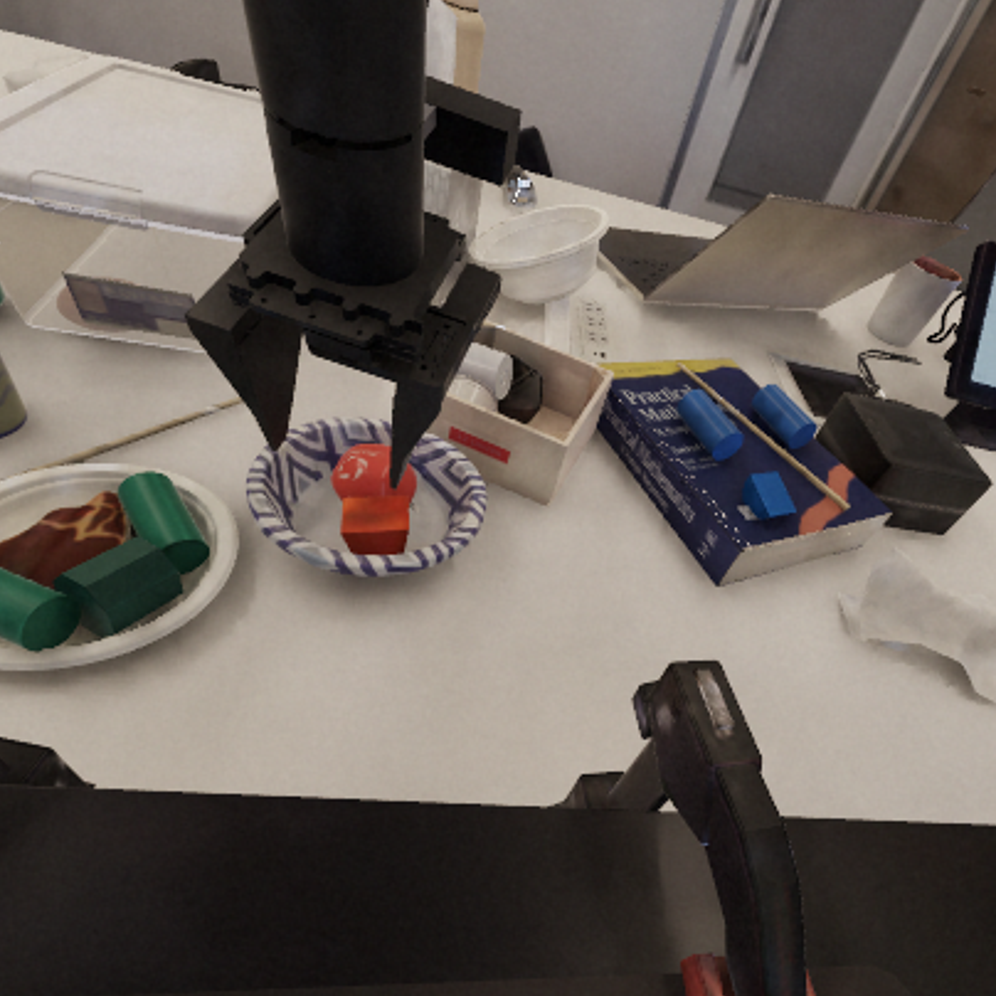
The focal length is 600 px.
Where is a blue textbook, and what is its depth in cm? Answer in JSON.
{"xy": [758, 551], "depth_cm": 45.3}
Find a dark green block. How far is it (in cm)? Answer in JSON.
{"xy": [117, 578], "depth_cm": 30.1}
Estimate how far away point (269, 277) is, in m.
0.25
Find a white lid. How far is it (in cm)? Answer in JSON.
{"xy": [45, 134], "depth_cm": 43.1}
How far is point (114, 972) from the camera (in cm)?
12.6
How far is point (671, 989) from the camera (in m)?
0.14
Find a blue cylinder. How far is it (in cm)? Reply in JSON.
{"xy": [701, 422], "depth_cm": 49.8}
